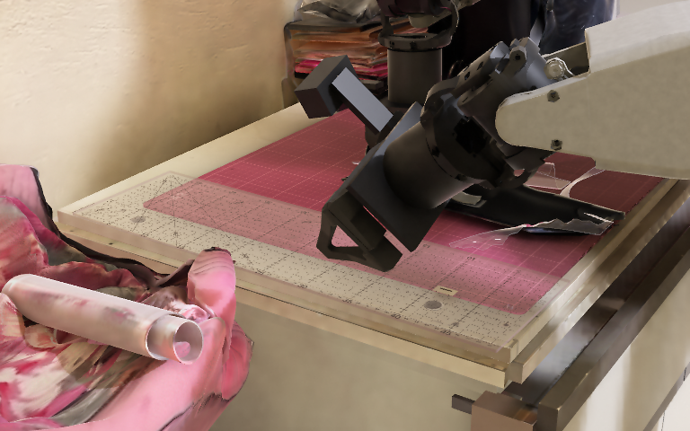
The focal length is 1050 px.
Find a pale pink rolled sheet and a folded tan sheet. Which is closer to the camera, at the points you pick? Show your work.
Pale pink rolled sheet: pixel (81, 320), depth ≈ 82.1 cm
Folded tan sheet: pixel (363, 35), depth ≈ 140.8 cm
Comparison: 82.1 < 140.8
Answer: pale pink rolled sheet
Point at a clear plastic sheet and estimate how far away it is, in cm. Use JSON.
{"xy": [490, 239], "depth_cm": 99.2}
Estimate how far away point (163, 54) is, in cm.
130.1
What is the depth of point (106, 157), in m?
1.256
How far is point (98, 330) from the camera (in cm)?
80.4
